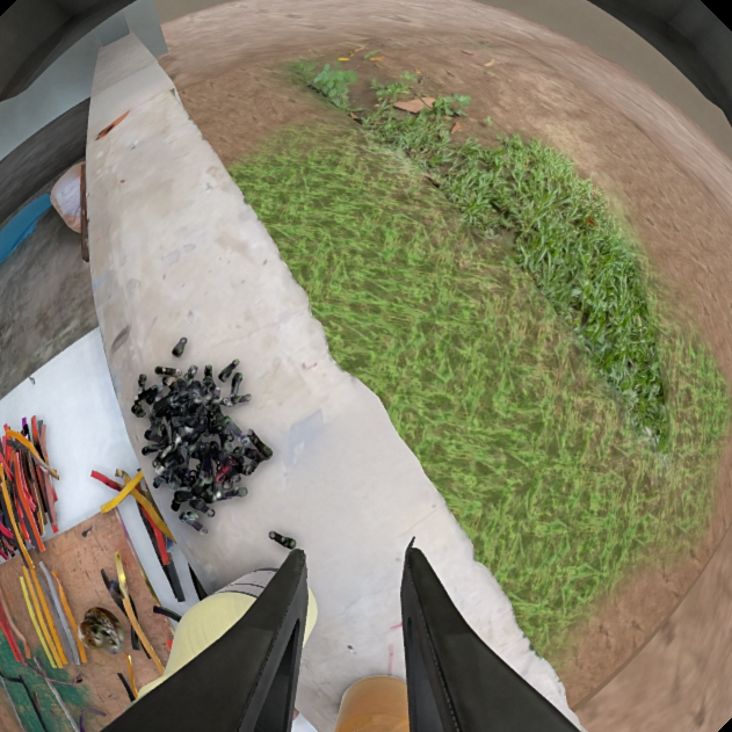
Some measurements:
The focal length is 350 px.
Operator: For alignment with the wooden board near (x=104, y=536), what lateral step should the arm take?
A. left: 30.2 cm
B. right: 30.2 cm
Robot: A
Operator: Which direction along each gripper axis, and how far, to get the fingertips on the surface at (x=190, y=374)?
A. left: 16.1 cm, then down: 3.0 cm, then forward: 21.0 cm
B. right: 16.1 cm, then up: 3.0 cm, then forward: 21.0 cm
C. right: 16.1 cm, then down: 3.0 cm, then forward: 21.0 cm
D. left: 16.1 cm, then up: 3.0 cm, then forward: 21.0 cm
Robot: A
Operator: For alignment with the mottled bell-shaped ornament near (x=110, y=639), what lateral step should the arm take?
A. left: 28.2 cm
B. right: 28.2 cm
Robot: A
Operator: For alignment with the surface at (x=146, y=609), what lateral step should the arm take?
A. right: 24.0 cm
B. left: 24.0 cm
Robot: B
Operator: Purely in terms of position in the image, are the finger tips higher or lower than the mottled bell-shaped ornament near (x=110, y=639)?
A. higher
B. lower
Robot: A
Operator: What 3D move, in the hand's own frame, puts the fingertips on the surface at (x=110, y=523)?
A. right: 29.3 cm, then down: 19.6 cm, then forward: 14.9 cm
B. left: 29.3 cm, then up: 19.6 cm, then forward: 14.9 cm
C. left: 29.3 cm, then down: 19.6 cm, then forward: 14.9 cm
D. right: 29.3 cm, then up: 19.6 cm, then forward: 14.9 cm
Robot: C
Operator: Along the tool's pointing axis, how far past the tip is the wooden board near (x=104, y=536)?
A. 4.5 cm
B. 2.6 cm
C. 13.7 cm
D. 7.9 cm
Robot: C
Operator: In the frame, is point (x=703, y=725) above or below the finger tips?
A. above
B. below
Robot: B
